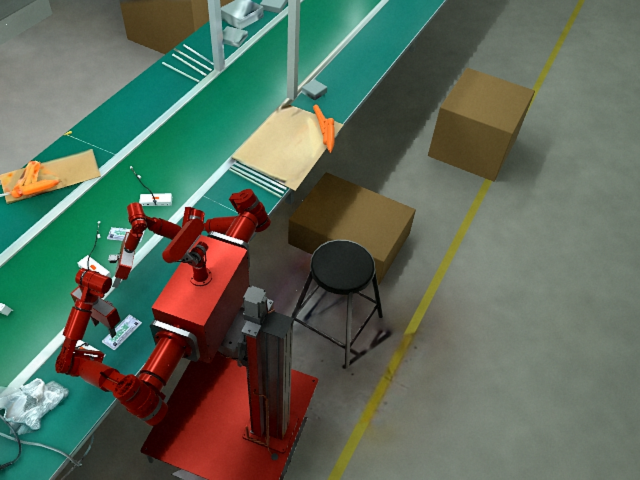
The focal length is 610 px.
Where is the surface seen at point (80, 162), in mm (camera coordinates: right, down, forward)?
(-1078, -349, 2723)

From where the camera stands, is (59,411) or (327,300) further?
(327,300)

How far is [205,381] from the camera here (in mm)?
2633

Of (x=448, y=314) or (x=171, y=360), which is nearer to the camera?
(x=171, y=360)

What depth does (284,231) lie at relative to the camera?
11.685 ft

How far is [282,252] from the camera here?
346.0cm

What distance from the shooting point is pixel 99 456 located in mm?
2670

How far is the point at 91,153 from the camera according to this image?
2.762 m

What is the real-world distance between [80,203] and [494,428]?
2.136m

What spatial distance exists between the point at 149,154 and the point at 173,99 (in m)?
0.412

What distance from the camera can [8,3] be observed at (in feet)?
4.033

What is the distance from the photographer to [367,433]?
2804 mm

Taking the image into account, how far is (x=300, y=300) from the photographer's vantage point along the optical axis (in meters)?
2.905

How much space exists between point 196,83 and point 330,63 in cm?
74.2

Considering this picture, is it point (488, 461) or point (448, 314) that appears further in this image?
point (448, 314)

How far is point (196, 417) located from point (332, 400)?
26.99 inches

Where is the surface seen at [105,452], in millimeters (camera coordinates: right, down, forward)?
(-951, 942, 2682)
